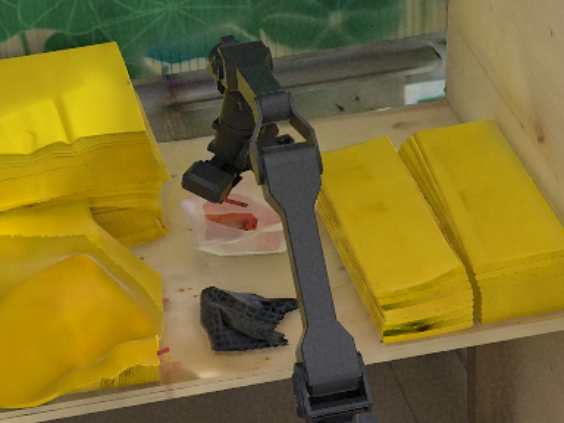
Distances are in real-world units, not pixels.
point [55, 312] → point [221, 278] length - 0.29 meters.
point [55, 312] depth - 2.82 meters.
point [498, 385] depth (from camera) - 3.18 meters.
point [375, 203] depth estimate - 2.99 meters.
